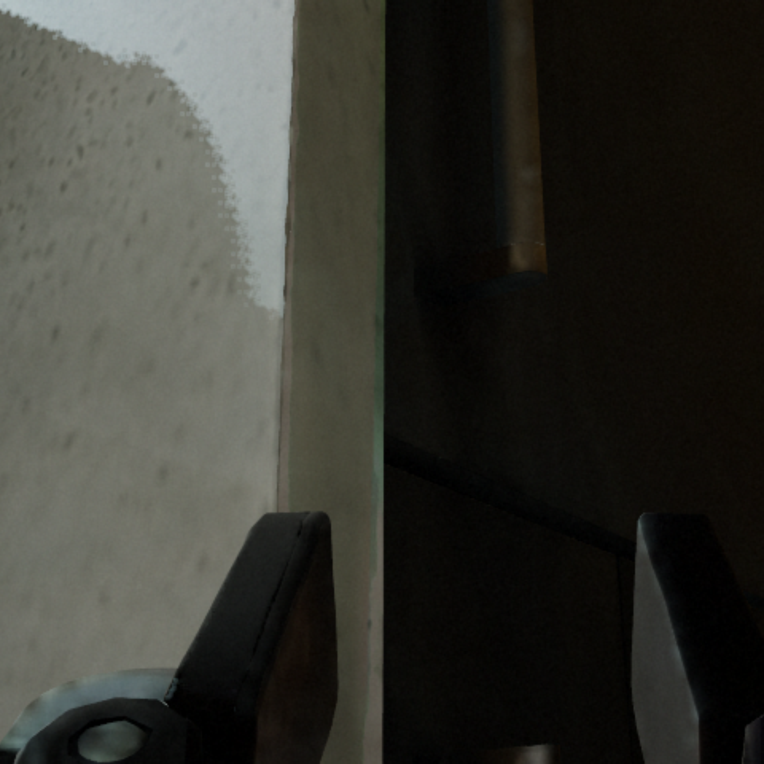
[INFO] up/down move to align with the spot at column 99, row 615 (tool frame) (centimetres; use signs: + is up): -6.7
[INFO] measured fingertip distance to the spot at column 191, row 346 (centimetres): 15.8
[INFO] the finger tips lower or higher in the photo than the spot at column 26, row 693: higher
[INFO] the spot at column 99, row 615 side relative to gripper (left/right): left
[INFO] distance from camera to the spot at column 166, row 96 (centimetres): 29.7
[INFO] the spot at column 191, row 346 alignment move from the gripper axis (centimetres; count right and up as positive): (-6.5, -1.5)
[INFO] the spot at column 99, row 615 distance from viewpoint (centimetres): 25.4
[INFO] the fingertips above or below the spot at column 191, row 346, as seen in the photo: below
